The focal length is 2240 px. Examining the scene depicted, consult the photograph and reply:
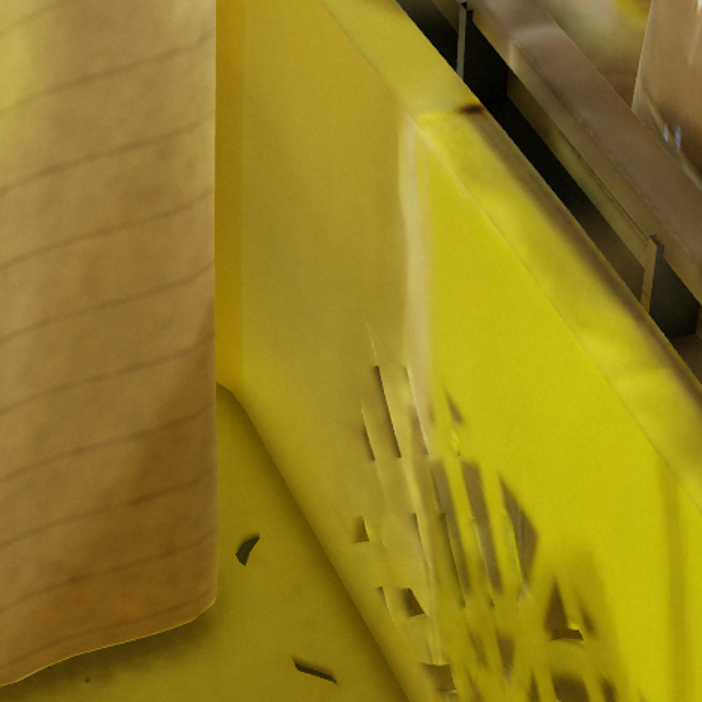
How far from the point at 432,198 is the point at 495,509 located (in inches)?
2.63

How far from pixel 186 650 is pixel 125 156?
0.483 feet

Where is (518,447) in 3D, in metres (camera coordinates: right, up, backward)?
(0.034, -0.020, -0.459)

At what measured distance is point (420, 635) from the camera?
1.748 feet

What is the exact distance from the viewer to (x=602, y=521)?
427mm

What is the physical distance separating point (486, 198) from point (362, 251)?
0.067 metres

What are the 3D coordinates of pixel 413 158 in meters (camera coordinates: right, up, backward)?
(0.013, 0.041, -0.479)

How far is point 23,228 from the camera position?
18.53 inches

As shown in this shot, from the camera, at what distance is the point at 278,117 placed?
0.547m

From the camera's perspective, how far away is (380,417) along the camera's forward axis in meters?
0.526

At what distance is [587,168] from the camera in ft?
1.577

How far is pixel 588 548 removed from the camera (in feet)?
1.425

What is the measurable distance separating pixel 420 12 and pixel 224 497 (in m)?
0.147

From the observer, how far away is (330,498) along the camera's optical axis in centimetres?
57.6

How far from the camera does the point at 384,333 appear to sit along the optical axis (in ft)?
1.686

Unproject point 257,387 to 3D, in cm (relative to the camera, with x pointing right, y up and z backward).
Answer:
(-2.6, -1.0, -61.6)
